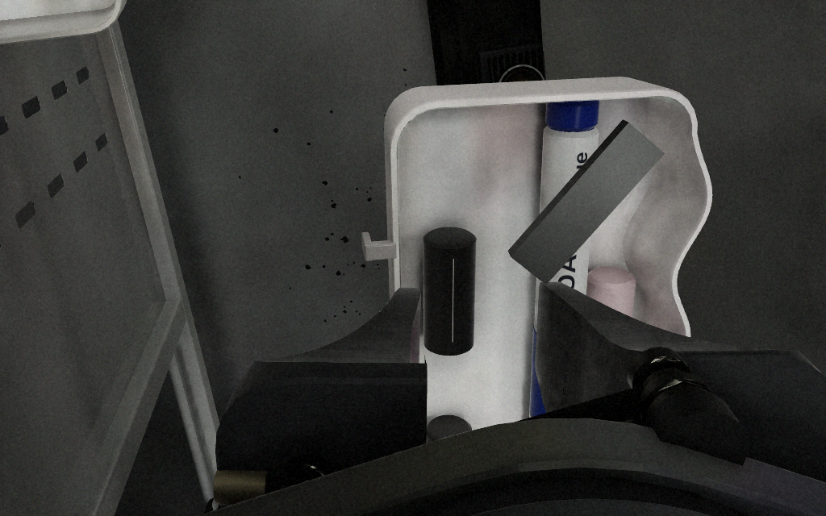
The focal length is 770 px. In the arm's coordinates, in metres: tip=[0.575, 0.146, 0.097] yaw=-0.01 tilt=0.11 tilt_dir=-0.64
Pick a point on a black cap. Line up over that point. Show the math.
Black cap: pixel (448, 268)
Going straight down, the gripper lands at: (437, 210)
Gap right in the picture ≈ 0.001 m
Gap up in the picture ≈ -0.012 m
Picture right, in the arm's axes = (cos(yaw), sin(yaw)) = (cos(-0.01), sin(-0.01)) = (1.000, -0.010)
Picture up, in the arm's axes = (-sin(yaw), cos(yaw)) = (0.010, 1.000)
Move = gap right · picture right + gap up · picture up = 0.001 · (1.000, -0.010) + (-0.012) · (0.010, 1.000) = (0.001, -0.012) m
Target = tip + move = (0.575, 0.146) + (0.001, -0.012) = (0.576, 0.134) m
Length of the move = √(0.001² + (-0.012)²) = 0.012 m
Lined up before the move (within 0.02 m)? 0.012 < 0.02, so yes
